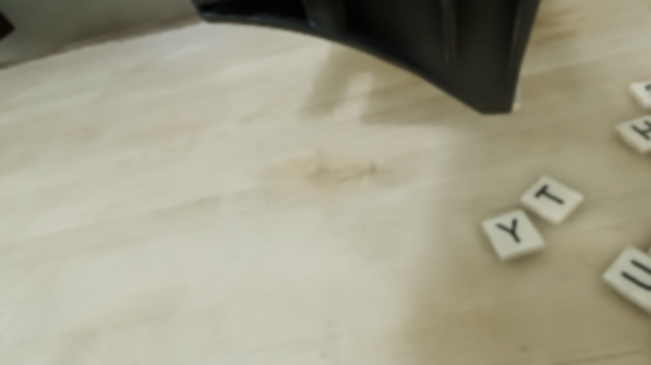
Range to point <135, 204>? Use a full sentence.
Point <135, 204> is at a depth of 24.2 cm.

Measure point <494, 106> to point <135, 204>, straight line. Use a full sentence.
Measured in 3D, the distance from point <494, 106> to point <135, 204> is 21.9 cm.

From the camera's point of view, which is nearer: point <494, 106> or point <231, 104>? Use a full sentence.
Of the two, point <494, 106> and point <231, 104>, the one nearest the camera is point <494, 106>.

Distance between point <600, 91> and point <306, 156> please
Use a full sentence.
A string stretched from point <600, 91> to point <306, 156> would measure 17.8 cm.

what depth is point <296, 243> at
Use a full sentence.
The estimated depth of point <296, 243> from the camera is 18.6 cm.

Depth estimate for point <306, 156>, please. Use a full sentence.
Point <306, 156> is at a depth of 22.8 cm.

